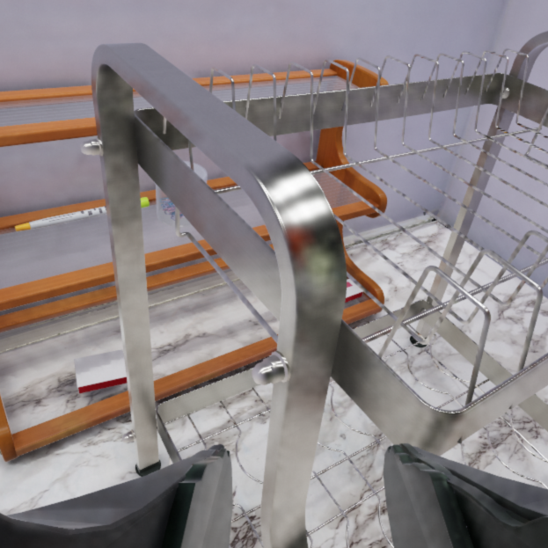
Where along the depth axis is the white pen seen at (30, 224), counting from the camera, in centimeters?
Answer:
55.7 centimeters
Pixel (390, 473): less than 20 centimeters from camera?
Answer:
yes
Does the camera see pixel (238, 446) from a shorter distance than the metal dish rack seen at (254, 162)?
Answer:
no
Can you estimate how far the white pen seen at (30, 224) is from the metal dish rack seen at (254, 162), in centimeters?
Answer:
46.8 centimeters
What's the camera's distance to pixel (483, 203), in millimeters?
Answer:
940 millimeters
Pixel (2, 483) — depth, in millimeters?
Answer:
507 millimeters
